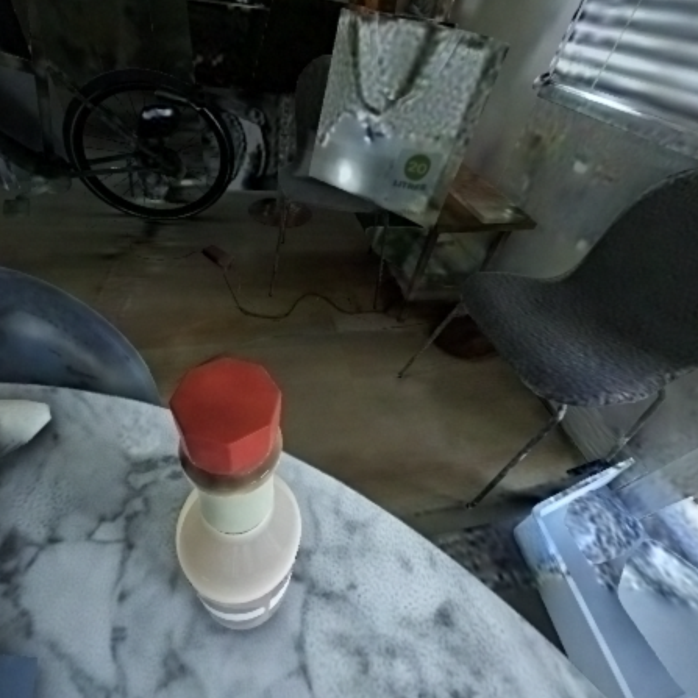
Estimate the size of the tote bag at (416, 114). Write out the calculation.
True size ≈ 47.0 cm
Edge pixels: (328, 78), (471, 137)
Apparent size = √((471 − 328)² + (137 − 78)²) = 155 px
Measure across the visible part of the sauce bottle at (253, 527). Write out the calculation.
True size ≈ 4.6 cm
Edge pixels: (176, 527), (301, 527)
Apparent size = 301 − 176 = 125 px
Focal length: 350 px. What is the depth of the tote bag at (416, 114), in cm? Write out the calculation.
Distance = focal length × true size ÷ apparent size = 350 × 47.0 ÷ 155 = 106.1 cm
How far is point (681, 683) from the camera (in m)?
0.708
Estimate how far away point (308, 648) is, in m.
0.186
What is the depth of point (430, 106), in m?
1.006
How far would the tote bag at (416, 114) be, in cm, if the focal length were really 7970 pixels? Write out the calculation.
Distance = focal length × true size ÷ apparent size = 7970 × 47.0 ÷ 155 = 2416.7 cm
